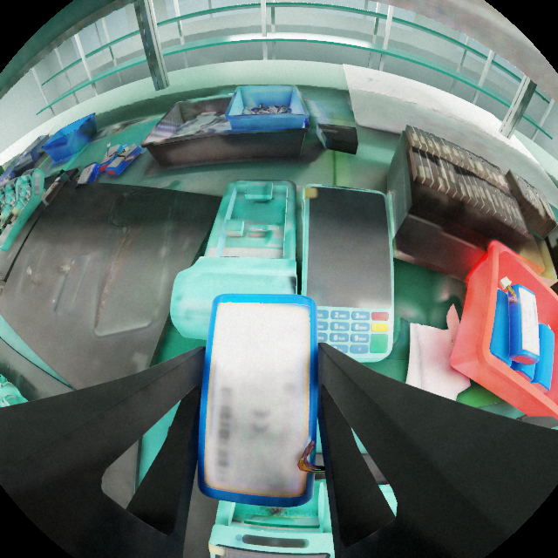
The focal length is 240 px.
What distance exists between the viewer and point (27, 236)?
244 mm

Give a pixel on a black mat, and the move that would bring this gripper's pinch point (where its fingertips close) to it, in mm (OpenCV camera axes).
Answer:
[33,219], offset (-446, -139, 183)

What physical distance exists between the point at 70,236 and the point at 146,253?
153 millimetres

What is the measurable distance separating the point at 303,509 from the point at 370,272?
188 millimetres

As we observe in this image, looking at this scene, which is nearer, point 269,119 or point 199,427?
point 199,427

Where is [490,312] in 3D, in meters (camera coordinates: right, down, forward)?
(0.155, 0.025, 0.125)

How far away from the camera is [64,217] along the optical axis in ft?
0.829

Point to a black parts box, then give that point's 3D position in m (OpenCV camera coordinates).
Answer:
(210, 147), at (-0.093, -0.179, 0.283)

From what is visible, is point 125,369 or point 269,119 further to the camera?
point 269,119

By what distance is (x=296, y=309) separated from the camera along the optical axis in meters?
0.072

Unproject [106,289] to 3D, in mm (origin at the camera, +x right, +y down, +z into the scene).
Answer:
(-178, 10, 202)

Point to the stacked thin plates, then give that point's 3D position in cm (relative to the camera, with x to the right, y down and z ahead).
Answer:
(430, 168), at (14.5, -10.5, 17.9)

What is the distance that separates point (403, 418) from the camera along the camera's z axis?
0.025m

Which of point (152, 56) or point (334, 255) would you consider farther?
point (152, 56)

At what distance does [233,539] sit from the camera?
7.6 centimetres

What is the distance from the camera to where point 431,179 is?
6.71 inches

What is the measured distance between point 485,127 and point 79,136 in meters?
1.177

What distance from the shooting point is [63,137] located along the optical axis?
33.4cm

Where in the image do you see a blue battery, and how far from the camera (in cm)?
(268, 400), 6.0 cm

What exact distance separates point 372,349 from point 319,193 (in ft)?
0.434

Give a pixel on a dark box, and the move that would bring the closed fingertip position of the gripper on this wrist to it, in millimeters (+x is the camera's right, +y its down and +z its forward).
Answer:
[416,221], offset (123, -77, 97)

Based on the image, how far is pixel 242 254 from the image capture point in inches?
8.01
